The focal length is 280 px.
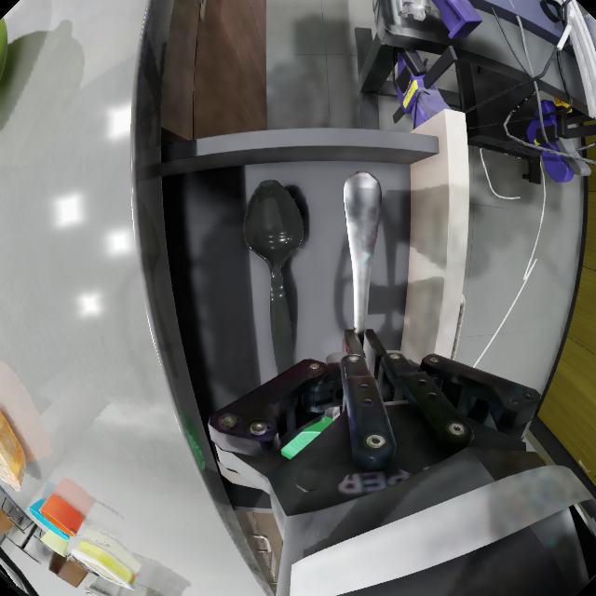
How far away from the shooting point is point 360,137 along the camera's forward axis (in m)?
0.184

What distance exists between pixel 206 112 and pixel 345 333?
33.0 centimetres

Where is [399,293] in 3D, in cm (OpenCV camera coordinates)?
(11.0, -0.5, 29.3)

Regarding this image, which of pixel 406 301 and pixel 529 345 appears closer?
pixel 406 301

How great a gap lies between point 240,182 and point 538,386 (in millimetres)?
1988

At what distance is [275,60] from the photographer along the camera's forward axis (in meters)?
0.823

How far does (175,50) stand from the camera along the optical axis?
7.32 inches

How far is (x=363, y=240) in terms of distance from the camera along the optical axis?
0.488 feet

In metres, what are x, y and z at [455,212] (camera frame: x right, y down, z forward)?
(0.121, -0.065, 0.185)

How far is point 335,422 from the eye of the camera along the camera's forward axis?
0.088 metres

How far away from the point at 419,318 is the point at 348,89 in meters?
1.018

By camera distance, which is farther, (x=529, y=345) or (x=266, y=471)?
(x=529, y=345)

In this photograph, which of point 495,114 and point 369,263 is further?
point 495,114

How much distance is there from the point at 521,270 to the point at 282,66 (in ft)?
4.558

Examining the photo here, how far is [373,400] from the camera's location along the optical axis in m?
0.085

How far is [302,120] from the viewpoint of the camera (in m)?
0.908

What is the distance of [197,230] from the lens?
27.8 cm

